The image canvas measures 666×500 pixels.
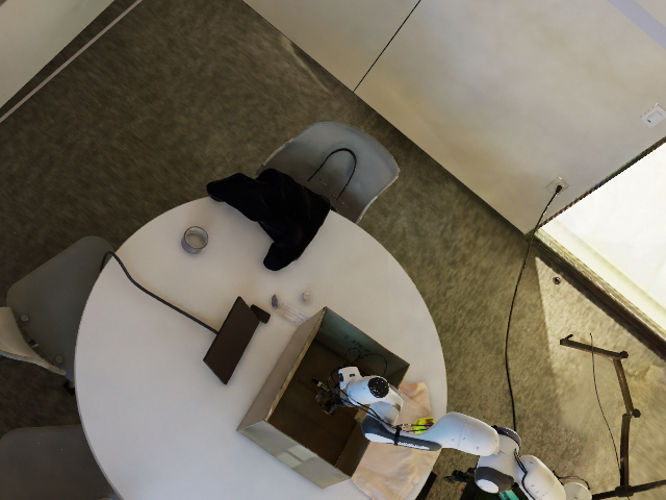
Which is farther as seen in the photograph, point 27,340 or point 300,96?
point 300,96

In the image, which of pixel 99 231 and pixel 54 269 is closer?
pixel 54 269

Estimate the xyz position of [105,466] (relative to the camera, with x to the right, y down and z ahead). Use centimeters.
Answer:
(-73.3, 69.6, 286.6)

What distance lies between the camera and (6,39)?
3.495 meters

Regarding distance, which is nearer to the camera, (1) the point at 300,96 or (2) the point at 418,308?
(2) the point at 418,308

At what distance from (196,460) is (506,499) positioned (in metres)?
1.152

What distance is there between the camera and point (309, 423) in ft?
10.367

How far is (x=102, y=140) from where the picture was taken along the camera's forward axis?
4068mm

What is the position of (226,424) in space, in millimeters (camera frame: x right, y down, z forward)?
(-366, 599, 3060)

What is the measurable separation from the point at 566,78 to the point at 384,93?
1.015m

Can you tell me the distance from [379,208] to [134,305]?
5.605 feet

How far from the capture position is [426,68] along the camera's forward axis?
168.38 inches

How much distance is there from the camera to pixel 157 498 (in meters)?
2.888

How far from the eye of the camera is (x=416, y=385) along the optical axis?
3.353 m

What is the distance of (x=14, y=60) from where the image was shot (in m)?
3.717

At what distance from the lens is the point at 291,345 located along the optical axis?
3.158m

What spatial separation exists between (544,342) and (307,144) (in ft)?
5.845
